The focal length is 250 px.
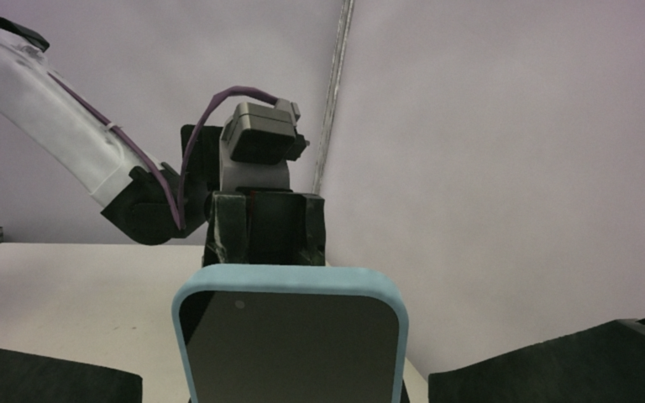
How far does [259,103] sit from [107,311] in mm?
566

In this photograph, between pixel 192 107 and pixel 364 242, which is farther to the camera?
pixel 192 107

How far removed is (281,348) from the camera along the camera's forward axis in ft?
0.27

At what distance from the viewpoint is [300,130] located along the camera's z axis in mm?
769

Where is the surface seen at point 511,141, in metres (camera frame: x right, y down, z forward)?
(0.224, -0.071, 0.301)

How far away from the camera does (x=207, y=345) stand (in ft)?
0.28

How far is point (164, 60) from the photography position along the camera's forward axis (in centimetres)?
60.8

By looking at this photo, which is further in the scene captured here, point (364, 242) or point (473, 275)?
point (364, 242)

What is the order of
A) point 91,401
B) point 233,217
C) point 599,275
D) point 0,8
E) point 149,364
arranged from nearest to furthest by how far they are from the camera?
point 91,401, point 233,217, point 599,275, point 149,364, point 0,8

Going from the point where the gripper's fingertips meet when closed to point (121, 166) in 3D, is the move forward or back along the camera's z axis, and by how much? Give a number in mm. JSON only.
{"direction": "forward", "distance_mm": 164}

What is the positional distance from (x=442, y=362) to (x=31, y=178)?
2.938ft

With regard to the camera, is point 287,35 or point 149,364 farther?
point 287,35

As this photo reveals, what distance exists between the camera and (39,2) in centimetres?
51.1

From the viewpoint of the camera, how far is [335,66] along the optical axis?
0.73 meters

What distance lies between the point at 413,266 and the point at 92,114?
0.46 m

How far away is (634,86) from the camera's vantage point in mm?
216

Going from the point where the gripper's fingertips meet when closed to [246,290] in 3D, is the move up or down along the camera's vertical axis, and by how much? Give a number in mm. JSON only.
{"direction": "up", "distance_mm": 25}

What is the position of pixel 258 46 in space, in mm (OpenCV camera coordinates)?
(-170, -409, 673)

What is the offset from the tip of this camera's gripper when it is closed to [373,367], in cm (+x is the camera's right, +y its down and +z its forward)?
(2.8, 0.2, 0.2)

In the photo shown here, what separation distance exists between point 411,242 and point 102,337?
0.48 m

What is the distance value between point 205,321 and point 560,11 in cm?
41.9

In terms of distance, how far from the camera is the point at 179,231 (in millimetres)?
255

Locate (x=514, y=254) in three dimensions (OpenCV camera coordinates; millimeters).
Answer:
(216, 60, 287)

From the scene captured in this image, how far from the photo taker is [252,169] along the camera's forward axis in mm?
204

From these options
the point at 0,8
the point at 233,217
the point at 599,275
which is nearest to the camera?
the point at 233,217

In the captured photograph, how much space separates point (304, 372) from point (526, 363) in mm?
65

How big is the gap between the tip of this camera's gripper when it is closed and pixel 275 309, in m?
0.02
